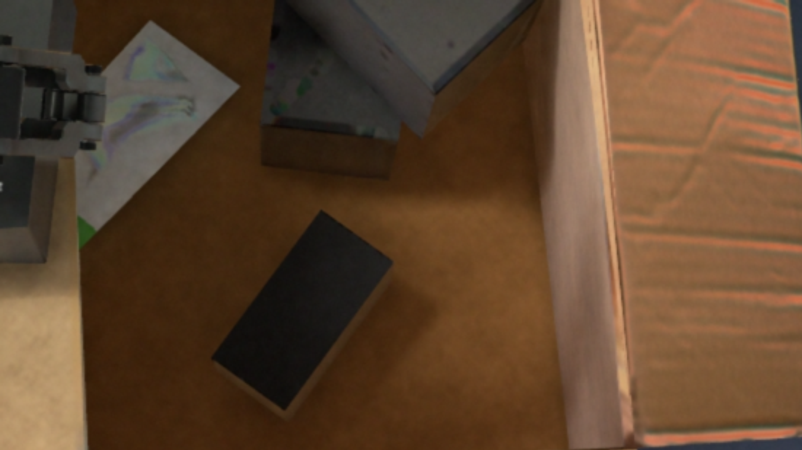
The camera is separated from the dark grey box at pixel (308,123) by 43.6 in.
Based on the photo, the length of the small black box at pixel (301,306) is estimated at 3.8 in.
